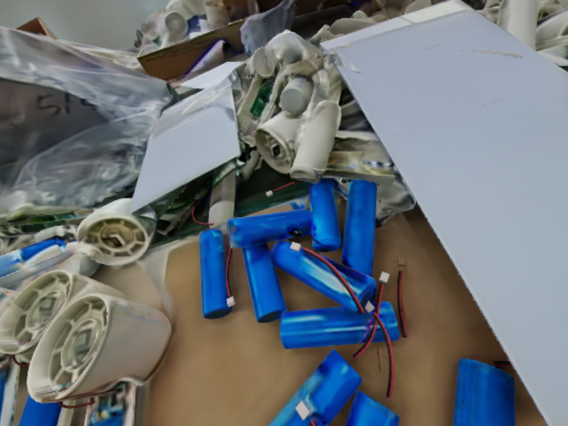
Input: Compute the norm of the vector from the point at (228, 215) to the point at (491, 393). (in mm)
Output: about 222 mm
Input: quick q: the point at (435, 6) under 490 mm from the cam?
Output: yes
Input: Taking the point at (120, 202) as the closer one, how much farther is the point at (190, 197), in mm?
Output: about 61 mm
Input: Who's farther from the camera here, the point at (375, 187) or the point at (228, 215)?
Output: the point at (228, 215)
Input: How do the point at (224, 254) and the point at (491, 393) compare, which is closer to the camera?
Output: the point at (491, 393)
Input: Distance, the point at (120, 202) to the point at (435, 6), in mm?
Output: about 356 mm
